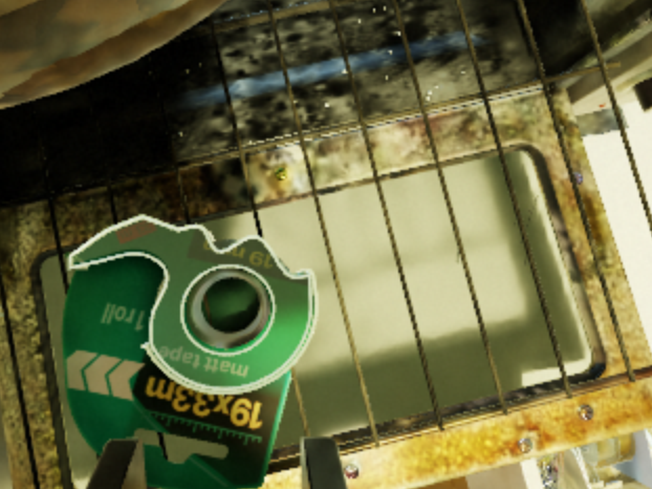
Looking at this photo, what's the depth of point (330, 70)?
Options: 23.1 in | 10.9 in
10.9 in
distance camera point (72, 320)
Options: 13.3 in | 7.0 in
7.0 in
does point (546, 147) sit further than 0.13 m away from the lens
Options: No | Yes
Yes
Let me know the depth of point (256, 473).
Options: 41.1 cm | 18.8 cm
18.8 cm
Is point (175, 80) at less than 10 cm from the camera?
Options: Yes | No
No
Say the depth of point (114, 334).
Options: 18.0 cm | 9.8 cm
18.0 cm
